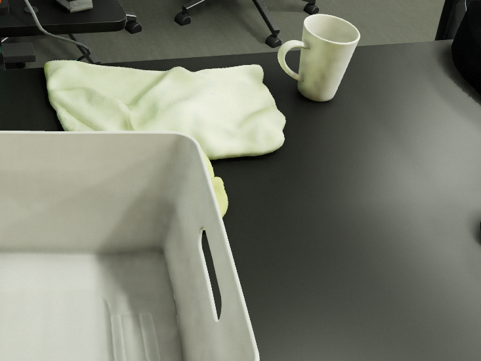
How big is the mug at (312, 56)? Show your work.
True span ~ 12.2 cm
Opposite edges: (298, 90), (331, 15)
Span in pixels = sqrt((331 - 298)**2 + (90 - 15)**2) = 82 px
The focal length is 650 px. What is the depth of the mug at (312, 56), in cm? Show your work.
Depth = focal length * true span / span in pixels = 650 * 12.2 / 82 = 96.7 cm
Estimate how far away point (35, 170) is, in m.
0.662
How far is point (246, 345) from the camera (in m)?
0.497
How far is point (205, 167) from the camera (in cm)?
62.6
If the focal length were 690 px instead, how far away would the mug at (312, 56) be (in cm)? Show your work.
Depth = focal length * true span / span in pixels = 690 * 12.2 / 82 = 102.7 cm
